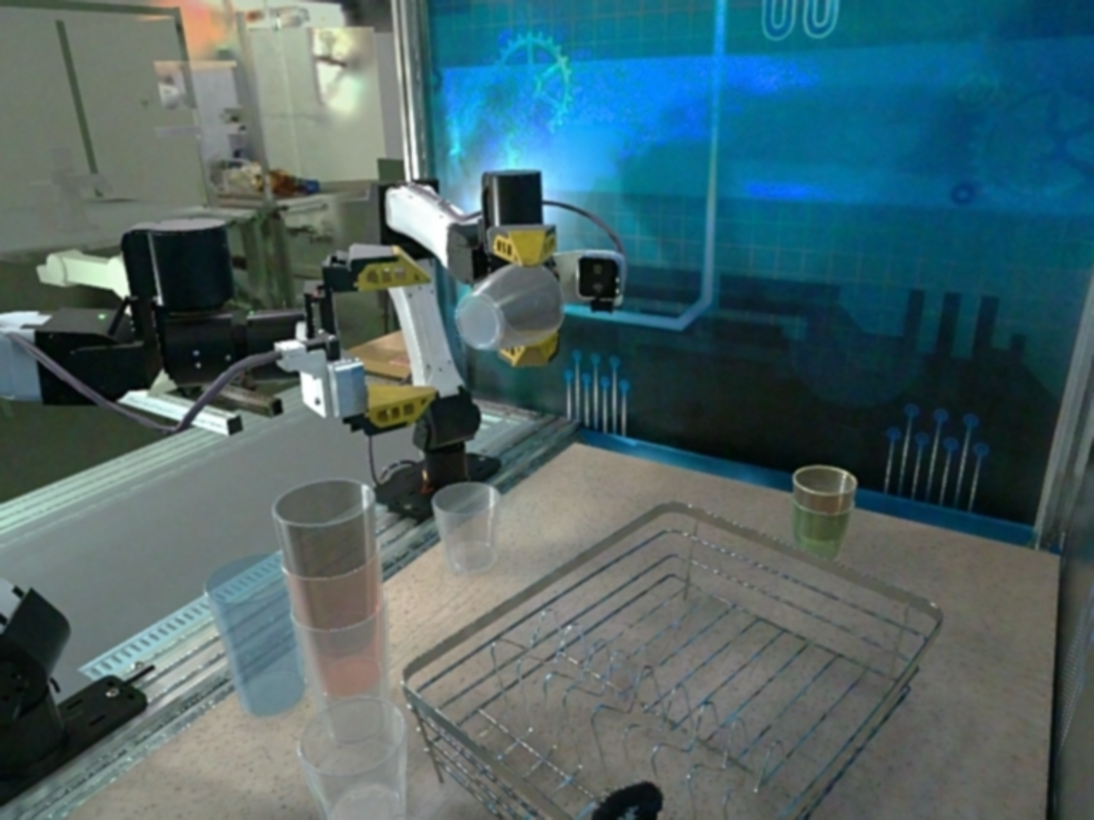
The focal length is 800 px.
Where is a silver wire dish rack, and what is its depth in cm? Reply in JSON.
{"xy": [435, 712], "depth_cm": 61.8}
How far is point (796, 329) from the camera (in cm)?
115.7
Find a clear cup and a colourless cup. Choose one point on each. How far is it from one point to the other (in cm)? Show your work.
Clear cup: pixel (322, 530), depth ≈ 63.4 cm
Colourless cup: pixel (536, 315), depth ≈ 67.8 cm
Difference across the image ≈ 24.4 cm
Depth difference = 67.8 - 63.4 = 4.4 cm
Distance = sqrt(difference across the image^2 + depth difference^2) = sqrt(24.4^2 + 4.4^2) = 24.8 cm
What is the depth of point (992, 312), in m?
1.017
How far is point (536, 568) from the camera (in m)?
0.997
